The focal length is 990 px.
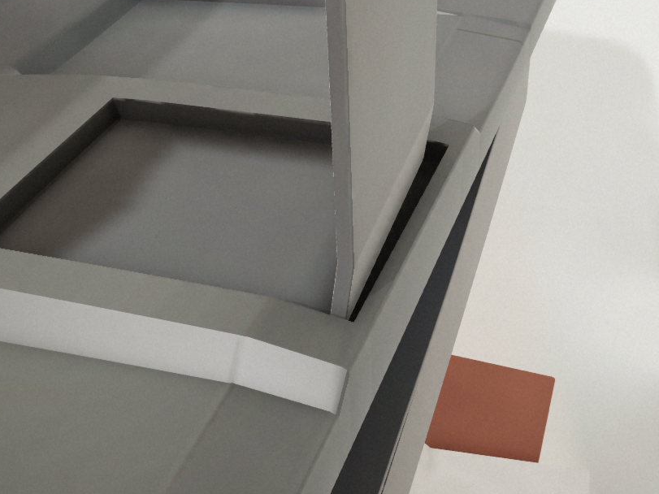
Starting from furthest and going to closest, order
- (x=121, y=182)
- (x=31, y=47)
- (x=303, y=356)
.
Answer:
(x=31, y=47) > (x=121, y=182) > (x=303, y=356)

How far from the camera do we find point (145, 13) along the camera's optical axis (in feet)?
1.185

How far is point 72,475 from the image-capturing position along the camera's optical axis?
18.1 centimetres

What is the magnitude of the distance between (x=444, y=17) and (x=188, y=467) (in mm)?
207

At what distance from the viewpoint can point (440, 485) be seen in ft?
2.139

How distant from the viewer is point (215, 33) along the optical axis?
0.341 metres

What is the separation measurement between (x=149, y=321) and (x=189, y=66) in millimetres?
139

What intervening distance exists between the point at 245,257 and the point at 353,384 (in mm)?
48

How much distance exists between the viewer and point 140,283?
213mm

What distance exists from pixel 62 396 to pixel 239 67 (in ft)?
0.492

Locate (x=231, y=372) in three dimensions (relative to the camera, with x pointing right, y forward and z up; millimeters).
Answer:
(-19, 197, -25)

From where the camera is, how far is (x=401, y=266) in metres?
0.220

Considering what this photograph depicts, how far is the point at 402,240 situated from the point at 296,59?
0.370ft

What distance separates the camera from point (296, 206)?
24.8 centimetres

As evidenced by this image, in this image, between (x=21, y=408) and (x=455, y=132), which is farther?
(x=455, y=132)

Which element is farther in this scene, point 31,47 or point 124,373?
point 31,47

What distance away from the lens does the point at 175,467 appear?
7.10 inches

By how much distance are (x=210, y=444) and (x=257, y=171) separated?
96mm

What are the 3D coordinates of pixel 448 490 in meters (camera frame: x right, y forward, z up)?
(0.077, 0.650, -0.159)

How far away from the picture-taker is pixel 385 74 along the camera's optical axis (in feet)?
0.646

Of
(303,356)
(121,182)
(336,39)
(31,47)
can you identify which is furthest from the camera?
(31,47)

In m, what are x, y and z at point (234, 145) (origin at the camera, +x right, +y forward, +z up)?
(-0.026, 0.274, 0.028)
